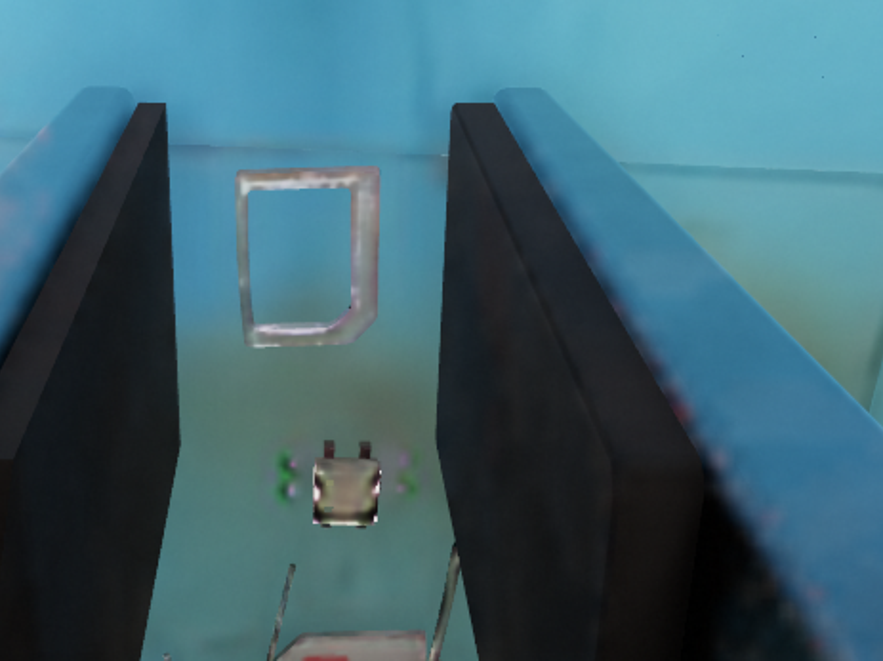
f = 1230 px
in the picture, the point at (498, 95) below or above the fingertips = above
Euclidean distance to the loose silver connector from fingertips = 2.5 centimetres
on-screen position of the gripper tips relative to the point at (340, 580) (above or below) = above
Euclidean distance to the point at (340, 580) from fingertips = 3.8 centimetres
